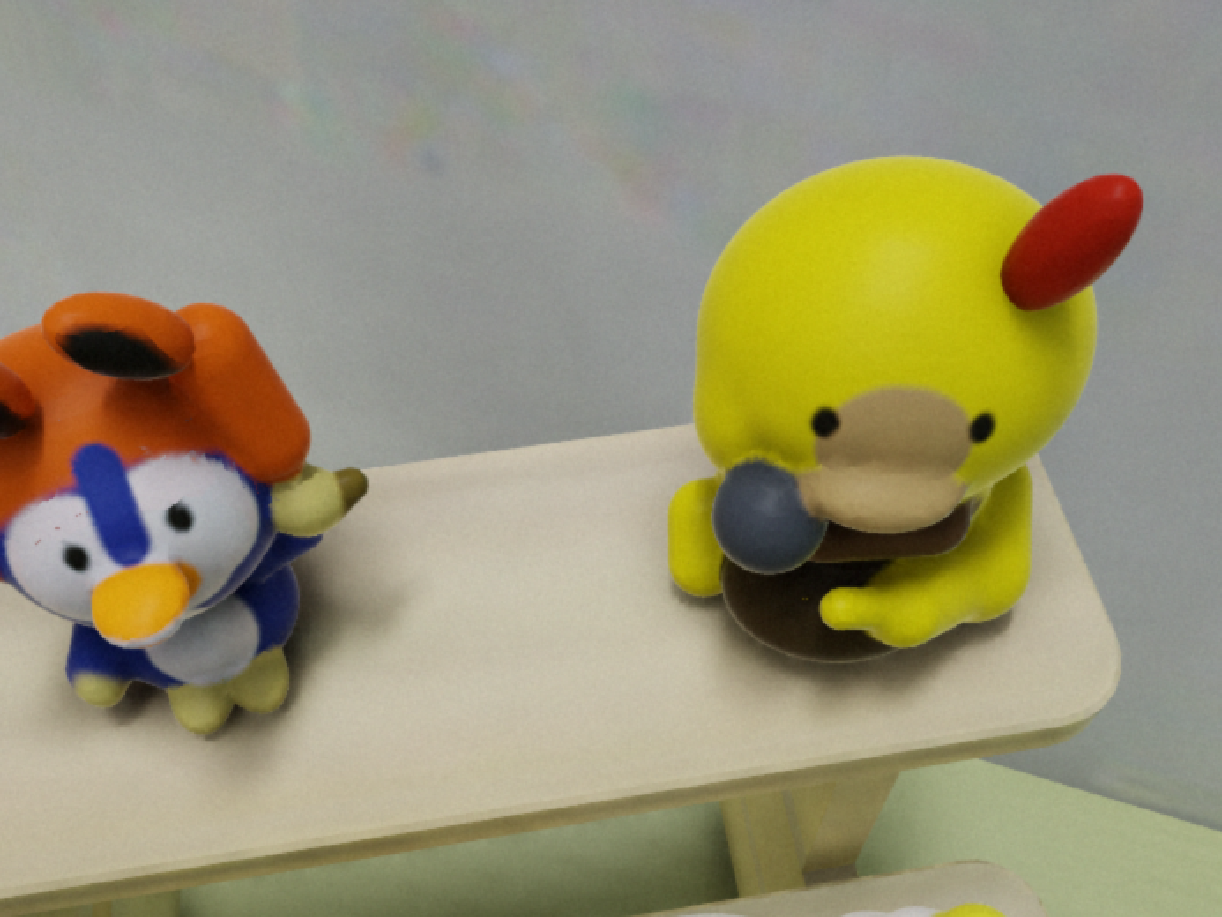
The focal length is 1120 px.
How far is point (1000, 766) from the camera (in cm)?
28.5
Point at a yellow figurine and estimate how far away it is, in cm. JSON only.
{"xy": [886, 295], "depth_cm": 9.5}
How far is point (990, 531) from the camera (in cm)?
12.6
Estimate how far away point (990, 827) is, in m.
0.277
